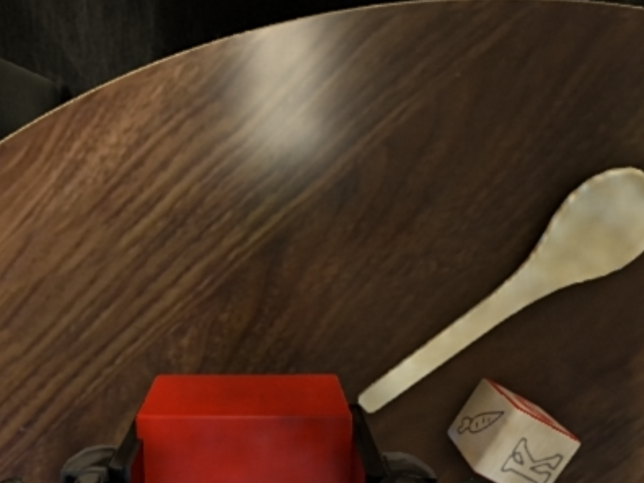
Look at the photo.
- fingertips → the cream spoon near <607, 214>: 17 cm
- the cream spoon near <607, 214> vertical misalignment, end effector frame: up: 7 cm
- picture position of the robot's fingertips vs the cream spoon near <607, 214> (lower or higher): lower
